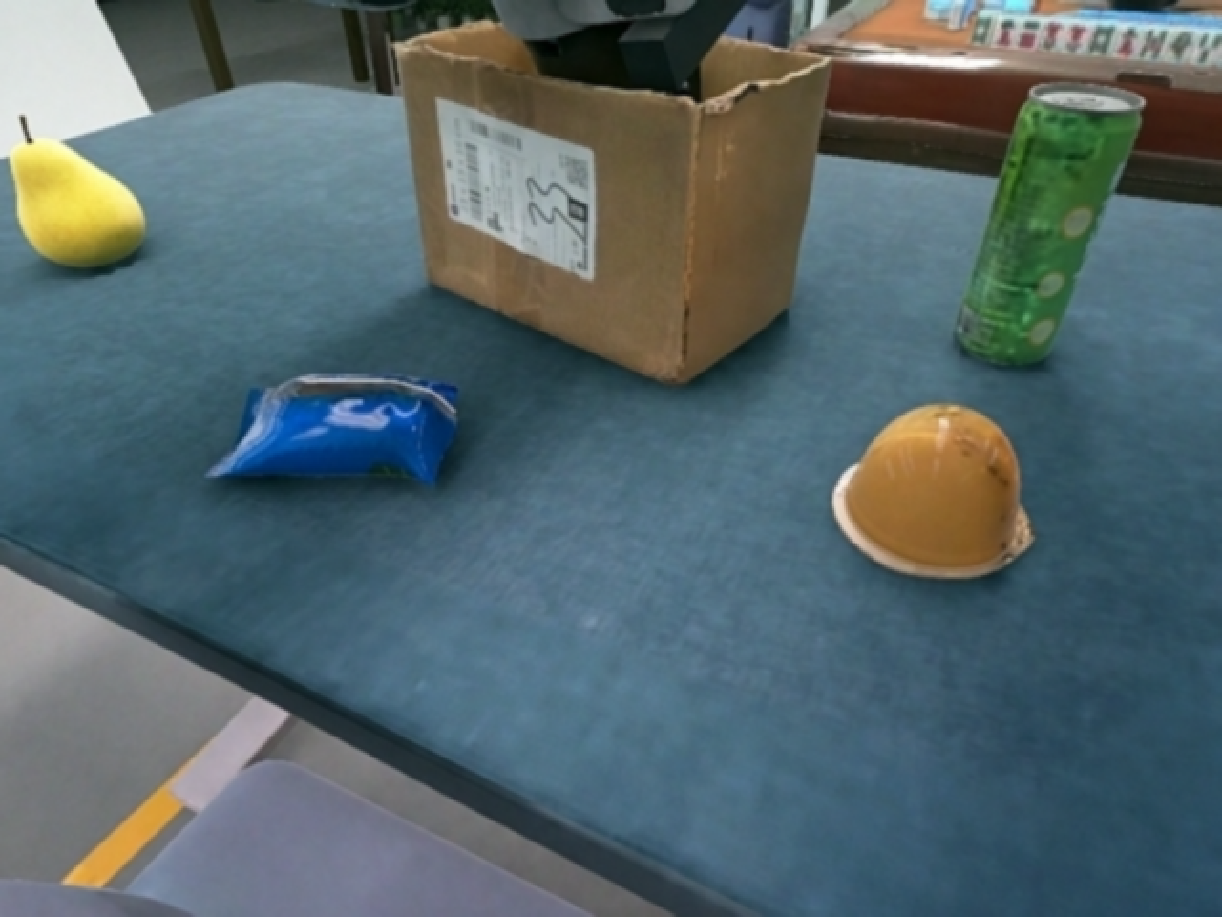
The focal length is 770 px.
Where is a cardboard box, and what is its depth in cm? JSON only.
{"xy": [562, 172], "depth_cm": 42.1}
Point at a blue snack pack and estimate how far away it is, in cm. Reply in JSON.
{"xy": [359, 411], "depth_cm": 37.1}
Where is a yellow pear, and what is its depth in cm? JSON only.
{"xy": [71, 209], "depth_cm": 55.1}
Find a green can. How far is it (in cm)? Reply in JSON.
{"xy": [1024, 316], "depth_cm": 44.3}
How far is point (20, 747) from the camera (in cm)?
109.2
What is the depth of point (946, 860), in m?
0.242
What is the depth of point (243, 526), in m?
0.363
